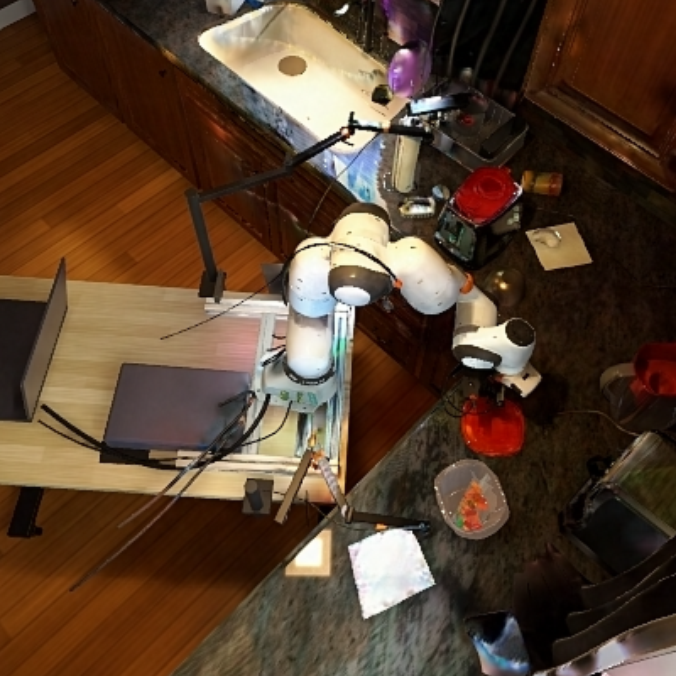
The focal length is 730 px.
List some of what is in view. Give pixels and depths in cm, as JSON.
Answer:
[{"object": "metal bowl", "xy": [514, 284], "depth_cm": 199.9}, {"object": "white paper sheet", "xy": [379, 561], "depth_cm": 170.9}, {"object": "laptop", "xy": [5, 330], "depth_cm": 208.3}, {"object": "red lid", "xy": [492, 196], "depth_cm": 197.2}]

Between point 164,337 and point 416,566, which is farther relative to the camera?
point 164,337

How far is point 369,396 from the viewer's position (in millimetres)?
2897

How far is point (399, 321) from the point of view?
256.1cm

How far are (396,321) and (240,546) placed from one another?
95.9cm

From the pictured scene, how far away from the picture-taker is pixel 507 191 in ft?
6.515

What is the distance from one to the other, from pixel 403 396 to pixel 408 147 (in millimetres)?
1160

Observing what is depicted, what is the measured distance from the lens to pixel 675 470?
144.9 centimetres

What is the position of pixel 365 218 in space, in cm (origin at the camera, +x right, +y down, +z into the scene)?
(5.4, -23.1, 139.0)

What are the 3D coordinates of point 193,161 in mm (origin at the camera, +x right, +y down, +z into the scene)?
(-614, -753, 3067)

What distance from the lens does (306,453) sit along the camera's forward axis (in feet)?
5.187

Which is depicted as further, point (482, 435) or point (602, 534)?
point (482, 435)

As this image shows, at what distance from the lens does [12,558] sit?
261.1cm

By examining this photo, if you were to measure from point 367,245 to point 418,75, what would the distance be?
43.04 inches

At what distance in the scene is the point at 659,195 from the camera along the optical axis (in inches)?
83.57

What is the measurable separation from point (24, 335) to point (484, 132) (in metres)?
1.511

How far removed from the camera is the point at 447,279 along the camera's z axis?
142.1cm

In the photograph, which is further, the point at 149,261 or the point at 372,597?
the point at 149,261
